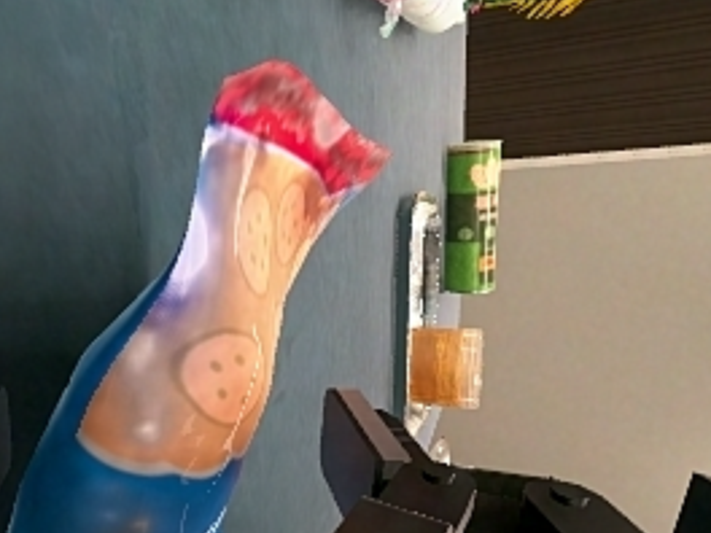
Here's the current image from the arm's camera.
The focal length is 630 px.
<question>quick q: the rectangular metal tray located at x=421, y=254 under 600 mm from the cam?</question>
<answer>no</answer>
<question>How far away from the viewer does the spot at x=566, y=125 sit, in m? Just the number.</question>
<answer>1.758</answer>
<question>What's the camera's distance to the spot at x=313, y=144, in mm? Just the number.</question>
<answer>158</answer>
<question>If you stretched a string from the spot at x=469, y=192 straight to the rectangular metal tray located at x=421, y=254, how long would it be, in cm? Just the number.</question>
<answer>18.7</answer>
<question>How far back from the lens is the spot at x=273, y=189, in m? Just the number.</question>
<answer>0.143</answer>
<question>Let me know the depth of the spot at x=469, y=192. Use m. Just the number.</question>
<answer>0.943</answer>
